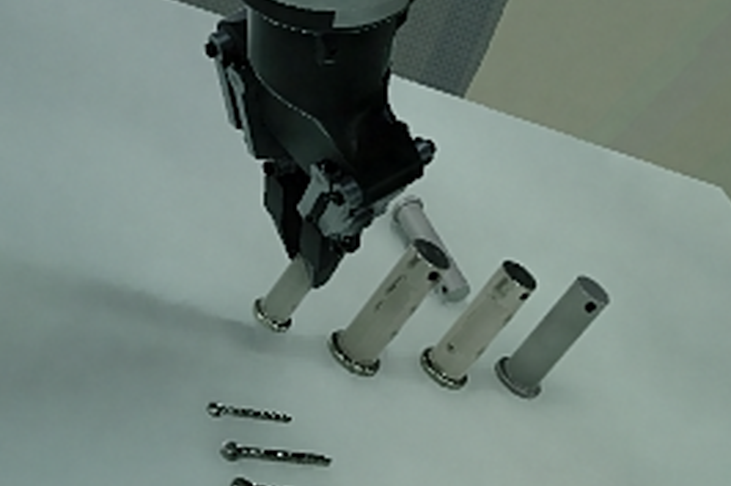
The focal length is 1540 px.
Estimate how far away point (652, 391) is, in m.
0.856
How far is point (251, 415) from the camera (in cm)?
61.0
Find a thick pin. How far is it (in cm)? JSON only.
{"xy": [548, 341], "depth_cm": 74.5}
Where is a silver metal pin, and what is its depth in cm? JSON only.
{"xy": [298, 286], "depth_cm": 63.4}
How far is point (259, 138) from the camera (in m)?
0.567
